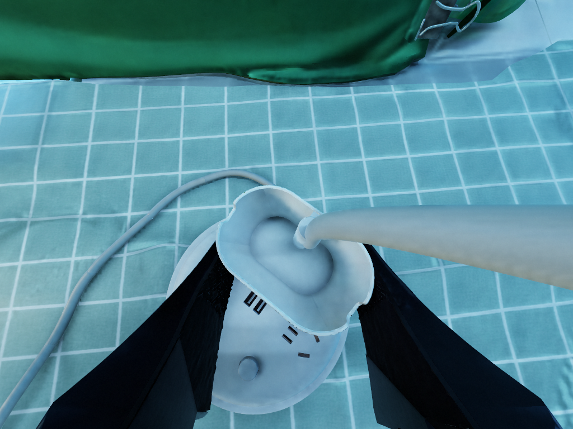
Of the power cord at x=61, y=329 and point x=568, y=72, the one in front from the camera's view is the power cord at x=61, y=329.
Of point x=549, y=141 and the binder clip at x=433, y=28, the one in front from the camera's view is the binder clip at x=433, y=28.
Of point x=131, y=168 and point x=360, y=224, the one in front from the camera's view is point x=360, y=224.
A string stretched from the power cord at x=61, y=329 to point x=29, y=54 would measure 269 millimetres.
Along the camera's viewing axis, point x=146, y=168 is 175 millimetres out.
